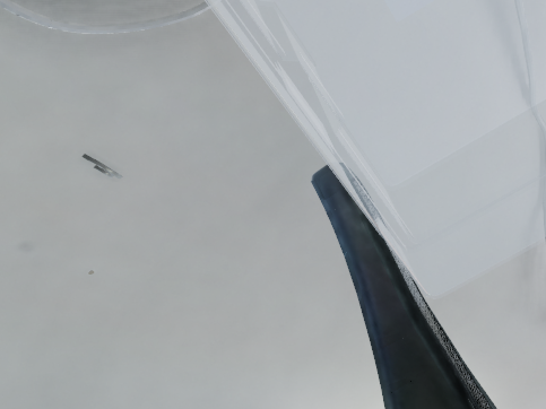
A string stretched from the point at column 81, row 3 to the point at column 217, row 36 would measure 3.8 centimeters.
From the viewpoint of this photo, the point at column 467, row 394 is 18.4 centimeters away.
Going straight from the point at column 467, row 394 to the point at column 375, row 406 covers 28.0 centimeters.
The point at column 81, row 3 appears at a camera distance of 22.1 centimeters.
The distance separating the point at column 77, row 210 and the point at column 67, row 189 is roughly 1.0 centimeters.
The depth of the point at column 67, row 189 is 26.3 centimeters.
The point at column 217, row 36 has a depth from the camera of 24.6 centimeters.
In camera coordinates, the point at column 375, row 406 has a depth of 45.8 centimeters.
